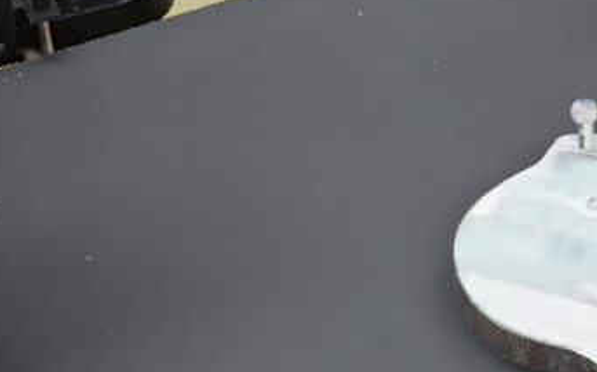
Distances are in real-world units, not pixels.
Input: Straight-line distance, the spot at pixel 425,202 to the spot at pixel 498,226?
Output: roughly 0.06 m
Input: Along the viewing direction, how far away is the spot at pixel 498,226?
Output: roughly 1.32 m
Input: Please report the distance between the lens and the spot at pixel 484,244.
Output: roughly 1.31 m
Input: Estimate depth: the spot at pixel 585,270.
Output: roughly 1.29 m
